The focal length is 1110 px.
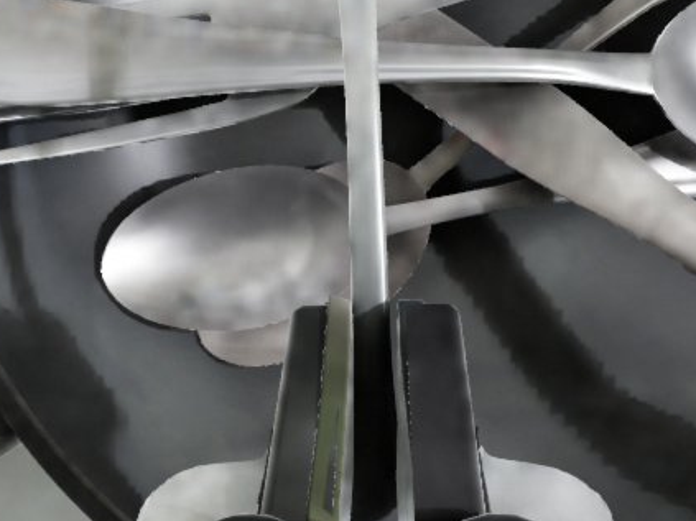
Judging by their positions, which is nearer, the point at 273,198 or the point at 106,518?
the point at 106,518

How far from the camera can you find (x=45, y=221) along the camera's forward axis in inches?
7.68

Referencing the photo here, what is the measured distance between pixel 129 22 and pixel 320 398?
8.6 cm

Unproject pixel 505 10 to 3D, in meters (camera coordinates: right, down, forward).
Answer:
(0.030, -0.047, 0.208)

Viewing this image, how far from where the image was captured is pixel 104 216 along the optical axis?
20.5cm

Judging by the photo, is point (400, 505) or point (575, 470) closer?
point (400, 505)

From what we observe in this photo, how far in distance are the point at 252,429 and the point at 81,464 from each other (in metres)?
0.04

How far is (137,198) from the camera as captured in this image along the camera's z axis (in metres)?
0.21

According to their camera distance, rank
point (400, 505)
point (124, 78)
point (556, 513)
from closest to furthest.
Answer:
point (556, 513) → point (400, 505) → point (124, 78)

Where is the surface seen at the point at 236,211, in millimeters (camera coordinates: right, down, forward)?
(-21, -9, 205)

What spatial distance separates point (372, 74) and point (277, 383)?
3.53 inches

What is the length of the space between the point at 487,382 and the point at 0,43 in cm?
10.5

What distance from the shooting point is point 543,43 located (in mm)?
208

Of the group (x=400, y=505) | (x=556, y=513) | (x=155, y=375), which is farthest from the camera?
(x=155, y=375)

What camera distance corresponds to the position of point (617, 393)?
20.7cm

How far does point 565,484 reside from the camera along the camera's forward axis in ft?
0.35

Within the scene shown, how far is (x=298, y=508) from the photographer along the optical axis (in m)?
0.10

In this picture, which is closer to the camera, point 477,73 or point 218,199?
point 477,73

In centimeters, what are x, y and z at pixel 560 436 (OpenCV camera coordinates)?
(3.9, 3.3, 20.6)

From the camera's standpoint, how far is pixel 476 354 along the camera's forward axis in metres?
0.21

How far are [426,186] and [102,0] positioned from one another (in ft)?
0.23

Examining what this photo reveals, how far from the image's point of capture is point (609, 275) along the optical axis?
208mm
